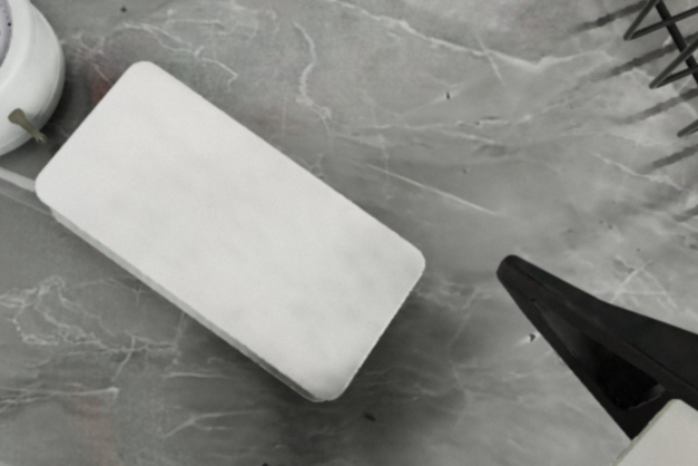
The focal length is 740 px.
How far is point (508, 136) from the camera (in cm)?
35.1
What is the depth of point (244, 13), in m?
0.352
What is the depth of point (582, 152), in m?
0.352
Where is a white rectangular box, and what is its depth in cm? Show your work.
Location: (229, 258)
Opposite edges: (80, 125), (380, 336)
Span in pixels = sqrt((380 - 80)^2 + (336 - 125)^2) = 367 px
True span: about 13.8 cm
Depth = focal length * true span / span in pixels = 740 * 13.8 / 367 = 27.8 cm
